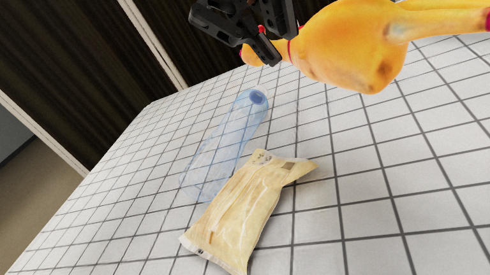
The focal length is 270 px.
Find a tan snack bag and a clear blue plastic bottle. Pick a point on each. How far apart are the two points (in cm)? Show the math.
Tan snack bag: pixel (251, 203), depth ≈ 28.5 cm
Clear blue plastic bottle: pixel (247, 114), depth ≈ 41.0 cm
Gap across the image ≈ 10.4 cm
Depth gap = 41.0 − 28.5 = 12.5 cm
Total distance = √(gap across the image² + depth gap²) = √(10.4² + 12.5²) = 16.3 cm
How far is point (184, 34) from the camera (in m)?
1.081
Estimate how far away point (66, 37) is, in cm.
93.8
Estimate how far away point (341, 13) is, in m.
0.190
